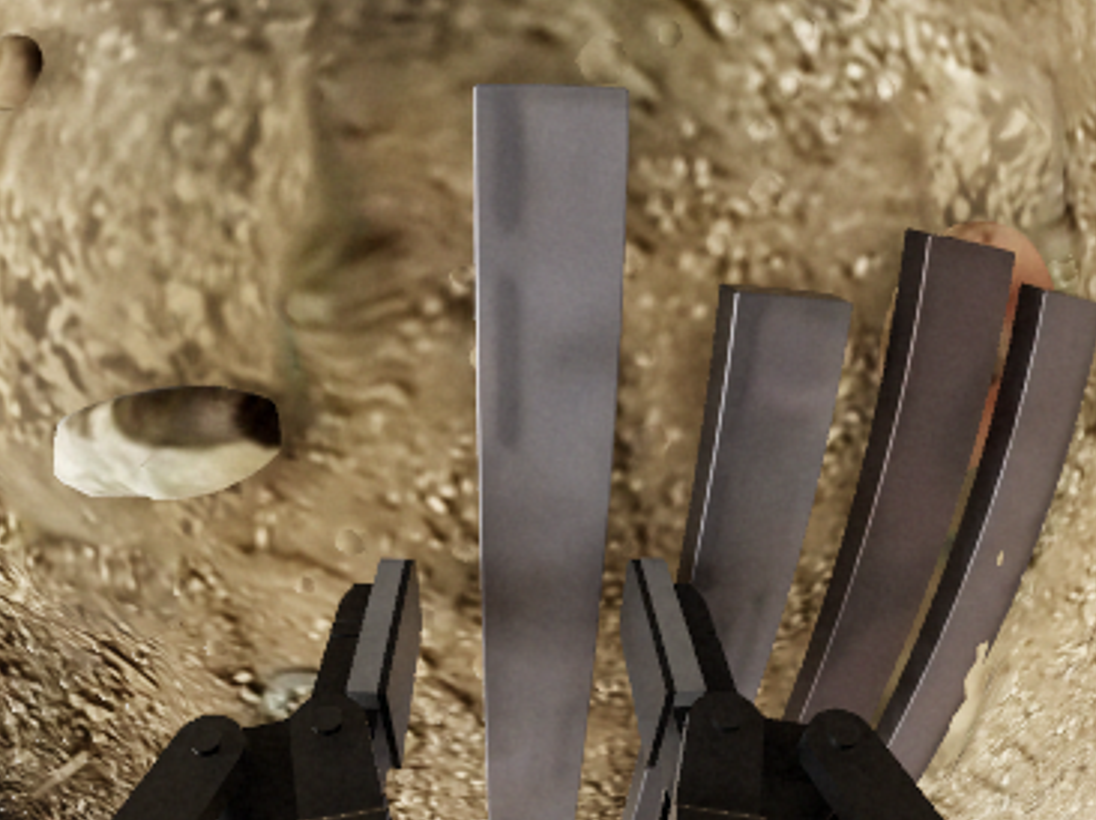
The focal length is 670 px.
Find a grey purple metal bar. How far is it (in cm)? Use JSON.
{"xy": [570, 249], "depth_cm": 10.4}
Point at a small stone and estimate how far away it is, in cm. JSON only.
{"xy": [193, 450], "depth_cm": 11.9}
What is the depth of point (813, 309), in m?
0.11
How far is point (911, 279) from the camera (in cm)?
11.1
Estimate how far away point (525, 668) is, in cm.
14.1
